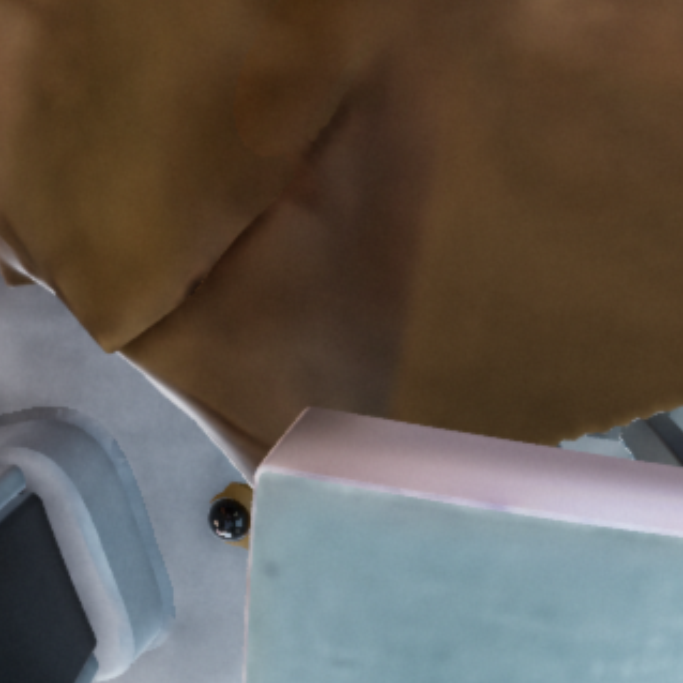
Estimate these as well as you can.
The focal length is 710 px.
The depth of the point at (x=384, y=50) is 25.1 centimeters.
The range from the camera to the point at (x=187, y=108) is 27.6 centimeters.
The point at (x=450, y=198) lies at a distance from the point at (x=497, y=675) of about 17.9 centimeters.
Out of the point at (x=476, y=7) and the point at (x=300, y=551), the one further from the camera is the point at (x=476, y=7).
